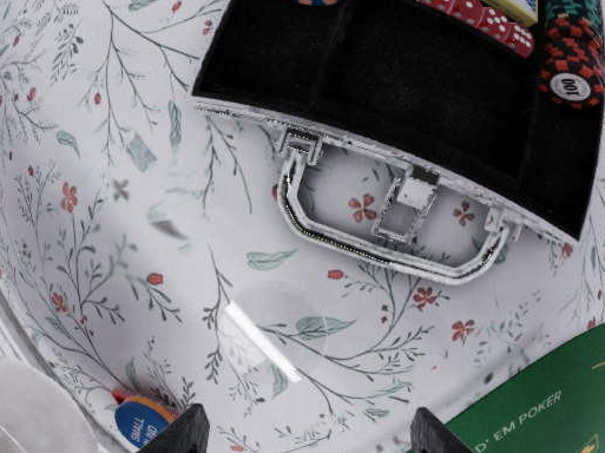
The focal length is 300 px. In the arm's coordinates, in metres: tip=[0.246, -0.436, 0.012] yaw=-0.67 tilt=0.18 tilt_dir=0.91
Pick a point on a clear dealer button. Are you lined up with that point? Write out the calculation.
Clear dealer button: pixel (270, 343)
Spot straight below the gripper: (311, 350)
Gap right in the picture ≈ -0.021 m
Gap up in the picture ≈ 0.004 m
Picture right, in the arm's axes = (cos(yaw), sin(yaw)) = (cos(-0.67), sin(-0.67)) = (0.784, -0.621)
Picture up, in the arm's axes = (-sin(yaw), cos(yaw)) = (0.621, 0.784)
Move = gap right × picture right + gap up × picture up = -0.021 × (0.784, -0.621) + 0.004 × (0.621, 0.784) = (-0.014, 0.016) m
New position = tip + move = (0.246, -0.436) + (-0.014, 0.016) = (0.232, -0.420) m
Distance to move = √((-0.014)² + 0.016²) = 0.021 m
Lined up (within 0.02 m)? 0.021 ≥ 0.02, so no
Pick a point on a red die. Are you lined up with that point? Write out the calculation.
Red die: pixel (467, 8)
Spot straight below the gripper: (311, 350)
Gap right in the picture ≈ 0.074 m
Gap up in the picture ≈ 0.179 m
Picture right, in the arm's axes = (cos(yaw), sin(yaw)) = (cos(-0.67), sin(-0.67)) = (0.784, -0.621)
Picture up, in the arm's axes = (-sin(yaw), cos(yaw)) = (0.621, 0.784)
Move = gap right × picture right + gap up × picture up = 0.074 × (0.784, -0.621) + 0.179 × (0.621, 0.784) = (0.169, 0.094) m
New position = tip + move = (0.246, -0.436) + (0.169, 0.094) = (0.415, -0.342) m
Distance to move = √(0.169² + 0.094²) = 0.193 m
Lined up (within 0.02 m)? 0.193 ≥ 0.02, so no
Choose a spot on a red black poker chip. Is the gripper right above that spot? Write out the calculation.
Red black poker chip: pixel (559, 86)
Spot straight below the gripper: (311, 350)
Gap right in the picture ≈ 0.133 m
Gap up in the picture ≈ 0.150 m
Picture right, in the arm's axes = (cos(yaw), sin(yaw)) = (cos(-0.67), sin(-0.67)) = (0.784, -0.621)
Picture up, in the arm's axes = (-sin(yaw), cos(yaw)) = (0.621, 0.784)
Move = gap right × picture right + gap up × picture up = 0.133 × (0.784, -0.621) + 0.150 × (0.621, 0.784) = (0.197, 0.035) m
New position = tip + move = (0.246, -0.436) + (0.197, 0.035) = (0.443, -0.401) m
Distance to move = √(0.197² + 0.035²) = 0.200 m
Lined up (within 0.02 m)? 0.200 ≥ 0.02, so no
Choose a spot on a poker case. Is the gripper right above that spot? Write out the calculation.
Poker case: pixel (393, 52)
Spot straight below the gripper: (311, 350)
Gap right in the picture ≈ 0.036 m
Gap up in the picture ≈ 0.149 m
Picture right, in the arm's axes = (cos(yaw), sin(yaw)) = (cos(-0.67), sin(-0.67)) = (0.784, -0.621)
Picture up, in the arm's axes = (-sin(yaw), cos(yaw)) = (0.621, 0.784)
Move = gap right × picture right + gap up × picture up = 0.036 × (0.784, -0.621) + 0.149 × (0.621, 0.784) = (0.121, 0.094) m
New position = tip + move = (0.246, -0.436) + (0.121, 0.094) = (0.367, -0.342) m
Distance to move = √(0.121² + 0.094²) = 0.153 m
Lined up (within 0.02 m)? 0.153 ≥ 0.02, so no
